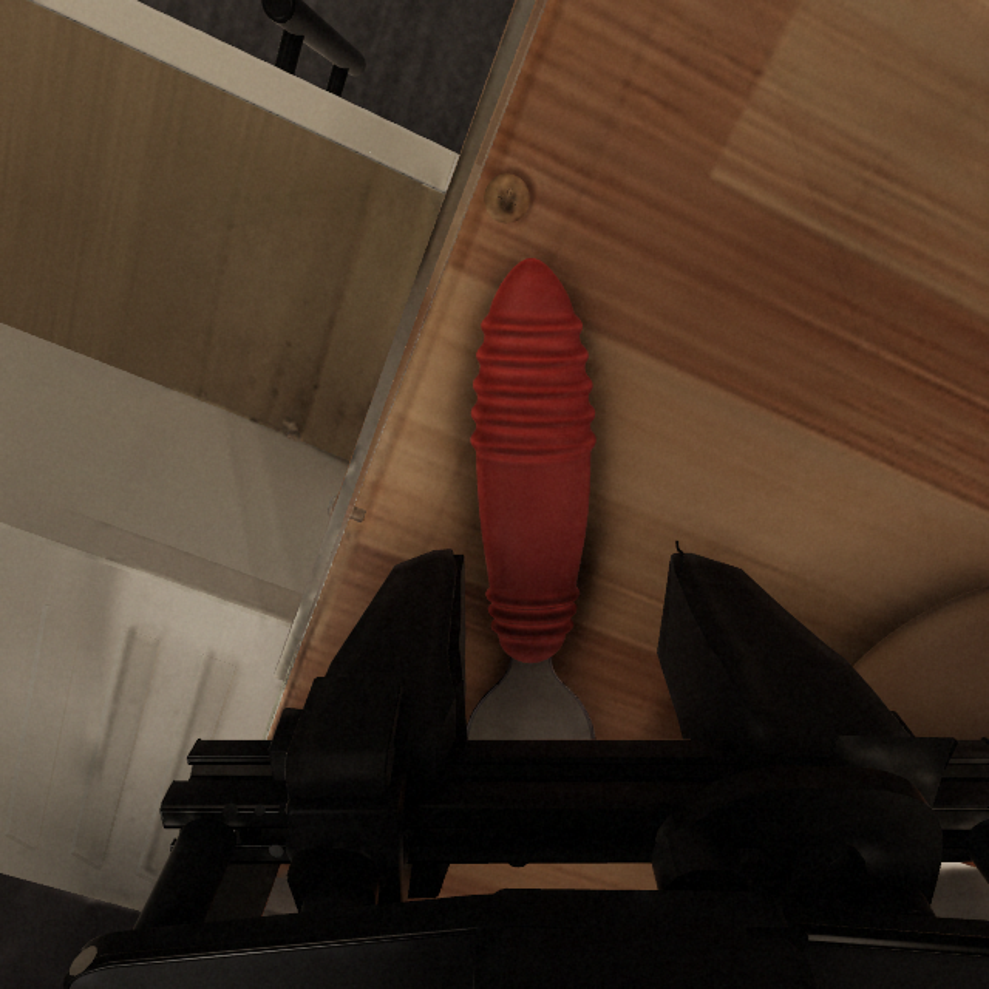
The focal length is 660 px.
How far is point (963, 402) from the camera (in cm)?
12.5
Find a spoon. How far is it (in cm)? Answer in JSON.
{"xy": [536, 362], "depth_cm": 11.3}
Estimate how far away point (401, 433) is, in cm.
13.0
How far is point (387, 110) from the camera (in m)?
0.630
